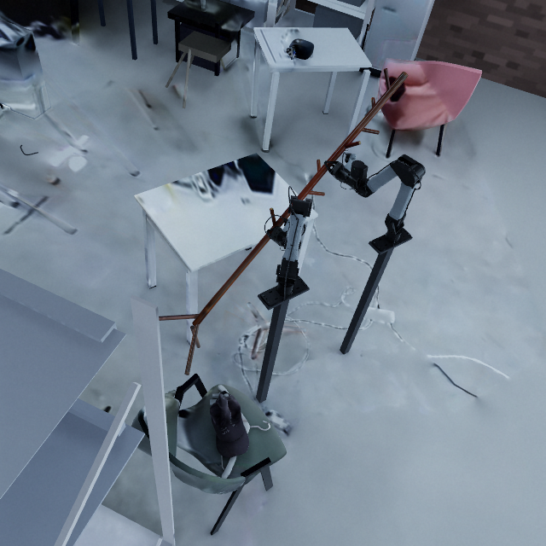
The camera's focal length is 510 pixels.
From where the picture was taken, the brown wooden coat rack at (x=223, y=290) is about 255 cm away.
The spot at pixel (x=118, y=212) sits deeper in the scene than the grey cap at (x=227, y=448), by 150 cm.
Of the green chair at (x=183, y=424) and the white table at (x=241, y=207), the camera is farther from the white table.
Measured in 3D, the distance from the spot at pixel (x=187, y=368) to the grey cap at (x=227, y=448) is 45 cm.
